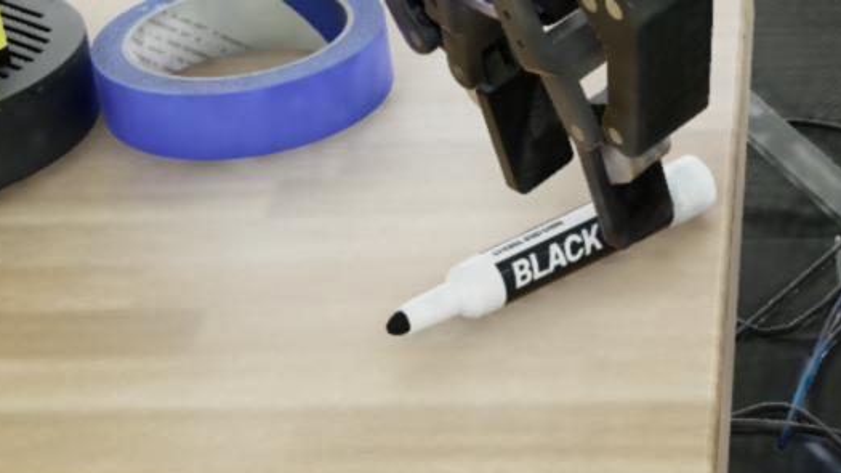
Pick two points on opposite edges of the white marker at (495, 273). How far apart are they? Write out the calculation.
True size ≈ 1.7 cm
Opposite edges: (484, 250), (509, 302)
Size in pixels = sqrt((509 - 484)^2 + (302 - 250)^2) = 58 px
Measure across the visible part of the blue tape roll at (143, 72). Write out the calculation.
True size ≈ 10.1 cm
Opposite edges: (96, 80), (394, 80)
Size in pixels = 394 - 96 = 298 px
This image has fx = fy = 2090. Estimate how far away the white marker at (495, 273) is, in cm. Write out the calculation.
Depth = focal length * true size / size in pixels = 2090 * 1.7 / 58 = 61.3 cm
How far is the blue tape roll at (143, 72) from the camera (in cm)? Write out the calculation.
Depth = focal length * true size / size in pixels = 2090 * 10.1 / 298 = 70.8 cm
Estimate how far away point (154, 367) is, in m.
0.596
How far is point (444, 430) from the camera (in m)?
0.558
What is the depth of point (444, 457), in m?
0.547
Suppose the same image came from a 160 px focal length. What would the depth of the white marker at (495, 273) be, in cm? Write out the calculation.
Depth = focal length * true size / size in pixels = 160 * 1.7 / 58 = 4.7 cm
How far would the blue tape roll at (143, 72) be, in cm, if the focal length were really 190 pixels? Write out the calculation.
Depth = focal length * true size / size in pixels = 190 * 10.1 / 298 = 6.4 cm
